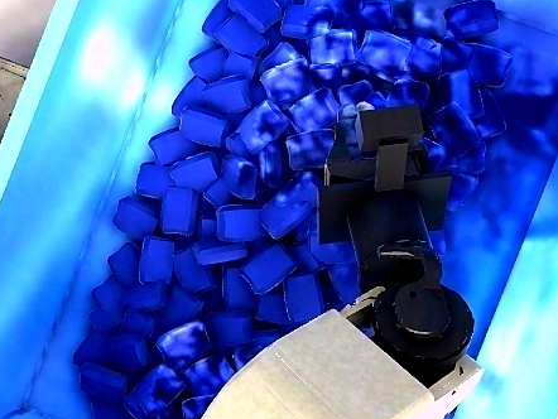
1. how far between the dark blue blocks at (142, 384) and the blue rectangular block at (307, 284)
(Unit: centimeters) Write numbers in words.
Eighteen centimetres.
2. What's the range from the camera to the blue rectangular block at (307, 284) (centimeters)? Write numbers in words.
Seventy-two centimetres.
3. Tell me how far into the scene the dark blue blocks at (142, 384) sits, measured from the camera. (Unit: centimeters) Write numbers in words.
Seventy-three centimetres.
4. what is distance of pixel (538, 245) to the camera
(Unit: centimeters) Write numbers in words.
Seventy centimetres.
